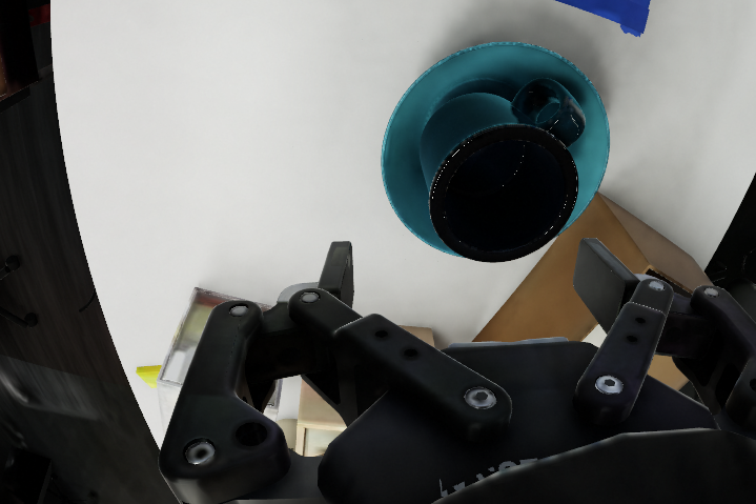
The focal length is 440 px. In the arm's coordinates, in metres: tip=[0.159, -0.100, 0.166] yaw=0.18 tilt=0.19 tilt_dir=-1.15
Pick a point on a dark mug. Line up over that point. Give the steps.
Dark mug: at (477, 172)
Spot straight below the gripper: (416, 111)
Offset right in the image ≈ 0.052 m
Offset up in the image ≈ -0.054 m
Image right, in the arm's axes = (cos(yaw), sin(yaw)) = (cos(0.18), sin(0.18)) = (0.984, 0.179)
Image up, in the arm's axes = (-sin(yaw), cos(yaw)) = (-0.179, 0.984)
Move = offset right * image right + offset up * image up = 0.052 * (0.984, 0.179) + (-0.054) * (-0.179, 0.984) = (0.061, -0.044) m
Target = tip + move = (0.159, -0.100) + (0.061, -0.044) = (0.220, -0.144) m
Length of the move = sqrt(0.061^2 + (-0.044)^2) = 0.075 m
Lined up before moving (within 0.02 m)? 0.075 >= 0.02, so no
